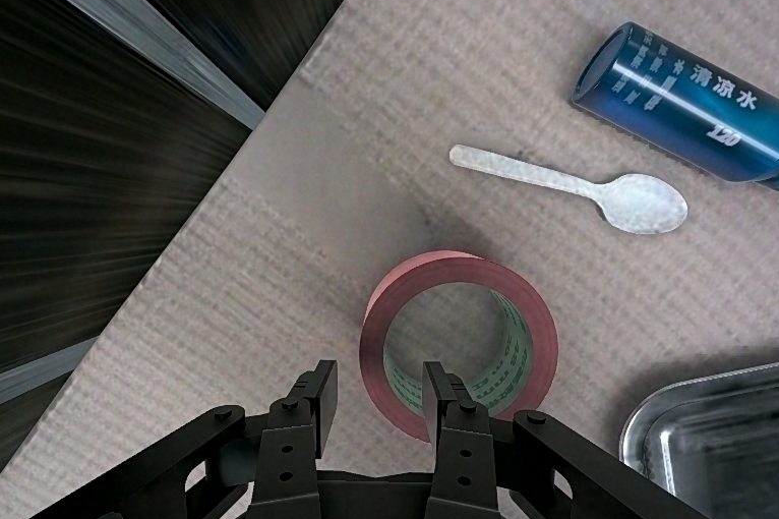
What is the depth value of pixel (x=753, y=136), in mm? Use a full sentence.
The camera sees pixel (x=753, y=136) at a depth of 171 mm.

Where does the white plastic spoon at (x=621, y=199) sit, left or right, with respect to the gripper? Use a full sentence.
The white plastic spoon lies to the gripper's right.

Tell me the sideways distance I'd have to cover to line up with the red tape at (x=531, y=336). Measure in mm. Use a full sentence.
The left-right offset of the red tape with respect to the end effector is 76 mm to the right.

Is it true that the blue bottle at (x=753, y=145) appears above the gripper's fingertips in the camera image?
Yes.

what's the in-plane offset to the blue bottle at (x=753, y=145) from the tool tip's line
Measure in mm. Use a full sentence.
The alignment correction needed for the blue bottle at (x=753, y=145) in the end effector's frame is 180 mm to the right and 106 mm up.

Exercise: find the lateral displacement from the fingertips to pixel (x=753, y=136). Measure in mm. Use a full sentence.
The lateral shift required before the jaws line up with pixel (x=753, y=136) is 178 mm to the right.

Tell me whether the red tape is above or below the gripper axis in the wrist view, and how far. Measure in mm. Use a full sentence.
Seen from the wrist camera, the red tape sits off the gripper axis vertically, at 12 mm up.

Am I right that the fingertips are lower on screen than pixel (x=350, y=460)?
No.

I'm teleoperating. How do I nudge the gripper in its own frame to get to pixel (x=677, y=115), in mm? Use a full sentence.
For the jaws to reach pixel (x=677, y=115), they need to travel 144 mm to the right, 120 mm up and 46 mm forward.

